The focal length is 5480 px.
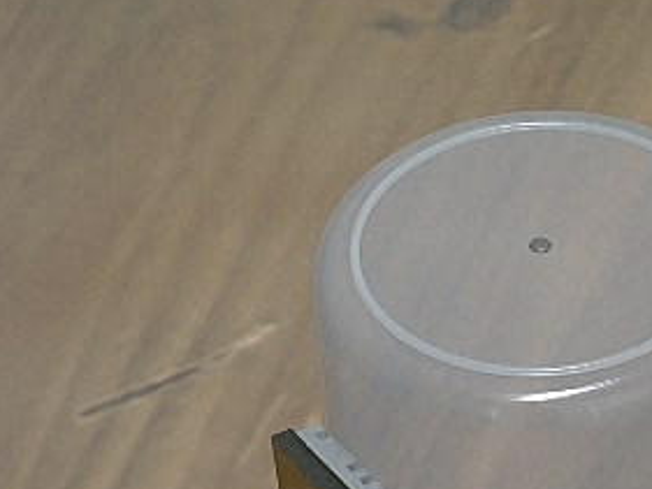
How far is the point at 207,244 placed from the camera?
3.131ft

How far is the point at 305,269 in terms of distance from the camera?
3.110 ft

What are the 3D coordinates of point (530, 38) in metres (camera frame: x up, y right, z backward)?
(0.037, 0.037, -0.991)

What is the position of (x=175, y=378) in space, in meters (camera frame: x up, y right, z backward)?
(-0.023, -0.026, -0.929)

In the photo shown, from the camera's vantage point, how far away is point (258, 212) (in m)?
0.960

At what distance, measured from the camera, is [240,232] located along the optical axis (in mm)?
956

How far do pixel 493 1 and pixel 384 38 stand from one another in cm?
2.2

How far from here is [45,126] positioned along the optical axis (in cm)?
98.1

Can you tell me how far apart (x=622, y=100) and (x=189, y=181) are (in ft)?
0.259

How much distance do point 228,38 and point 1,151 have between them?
50 millimetres

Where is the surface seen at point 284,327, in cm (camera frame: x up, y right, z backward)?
(-1.4, -0.7, -93.7)

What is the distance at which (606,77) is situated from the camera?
38.65 inches

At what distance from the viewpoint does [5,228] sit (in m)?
0.961

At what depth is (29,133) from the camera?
980 mm

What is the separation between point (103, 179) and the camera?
969 millimetres
